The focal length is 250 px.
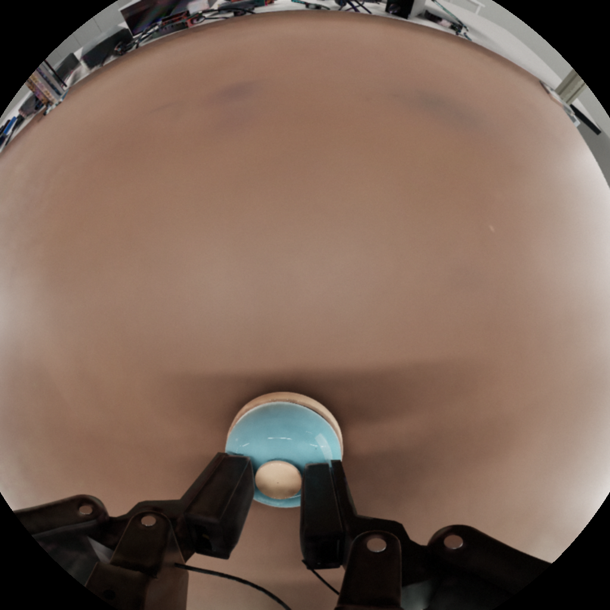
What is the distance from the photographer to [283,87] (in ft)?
0.557

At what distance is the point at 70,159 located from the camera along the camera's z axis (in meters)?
0.167

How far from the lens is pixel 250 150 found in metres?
0.158

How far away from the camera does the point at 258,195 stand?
152 millimetres

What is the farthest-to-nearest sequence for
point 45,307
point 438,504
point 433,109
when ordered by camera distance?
point 433,109 → point 45,307 → point 438,504

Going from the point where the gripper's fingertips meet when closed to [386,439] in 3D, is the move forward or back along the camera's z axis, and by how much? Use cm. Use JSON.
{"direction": "forward", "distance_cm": 3.8}

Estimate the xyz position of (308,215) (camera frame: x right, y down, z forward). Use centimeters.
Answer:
(0.2, -5.6, 14.9)

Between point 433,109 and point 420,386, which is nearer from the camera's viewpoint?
point 420,386

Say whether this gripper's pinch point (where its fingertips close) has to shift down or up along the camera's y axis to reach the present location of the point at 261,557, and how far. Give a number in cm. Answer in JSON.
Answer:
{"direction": "down", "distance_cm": 11.5}

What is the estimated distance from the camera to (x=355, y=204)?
15.1 centimetres

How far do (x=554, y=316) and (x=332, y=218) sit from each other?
8.53 inches

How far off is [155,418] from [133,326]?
0.064m

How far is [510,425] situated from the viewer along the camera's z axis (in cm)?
12.8

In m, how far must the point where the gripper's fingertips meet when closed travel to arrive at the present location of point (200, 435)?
0.067

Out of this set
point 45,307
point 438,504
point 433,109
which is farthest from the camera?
point 433,109

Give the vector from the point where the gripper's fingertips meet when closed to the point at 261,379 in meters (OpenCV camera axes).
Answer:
(-0.014, -0.034, 0.044)

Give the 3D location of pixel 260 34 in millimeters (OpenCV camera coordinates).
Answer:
(-66, -396, 198)

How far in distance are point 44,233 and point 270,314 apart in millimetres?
279

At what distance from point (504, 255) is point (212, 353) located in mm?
222

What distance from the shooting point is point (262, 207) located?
0.151m

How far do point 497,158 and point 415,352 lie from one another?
8.51 inches

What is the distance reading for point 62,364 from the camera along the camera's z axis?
5.32 inches

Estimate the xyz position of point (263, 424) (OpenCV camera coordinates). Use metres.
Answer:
(-0.019, 0.053, 0.101)

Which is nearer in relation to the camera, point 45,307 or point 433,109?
point 45,307

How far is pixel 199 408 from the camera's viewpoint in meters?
0.133

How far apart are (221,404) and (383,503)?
0.127 m
